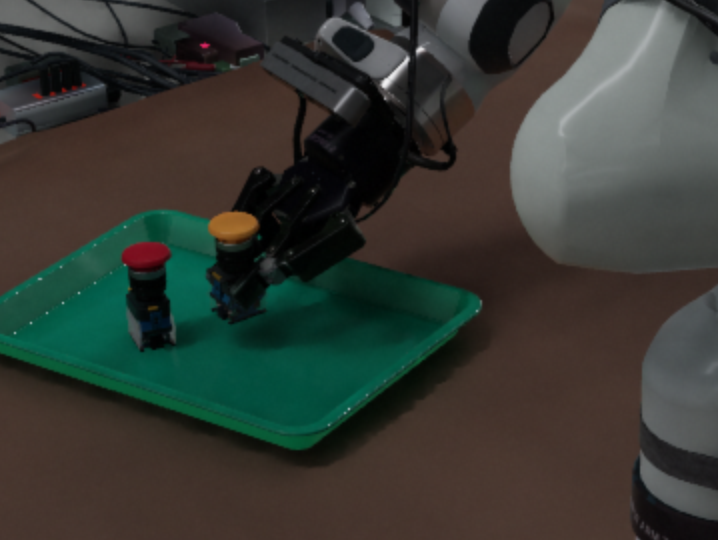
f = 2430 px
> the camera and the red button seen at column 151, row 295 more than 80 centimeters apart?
Yes.
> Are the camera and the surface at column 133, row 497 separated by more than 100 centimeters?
Yes.
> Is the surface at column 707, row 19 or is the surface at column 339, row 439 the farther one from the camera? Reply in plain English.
It would be the surface at column 339, row 439.
